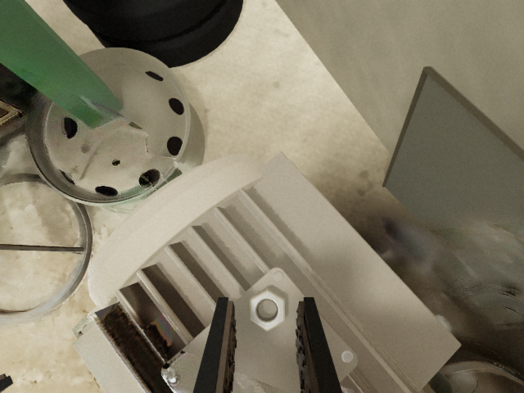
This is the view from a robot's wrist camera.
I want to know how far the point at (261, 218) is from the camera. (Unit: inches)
7.1
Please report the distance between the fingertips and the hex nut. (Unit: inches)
0.5
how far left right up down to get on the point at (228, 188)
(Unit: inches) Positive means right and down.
(-0.8, -1.2)
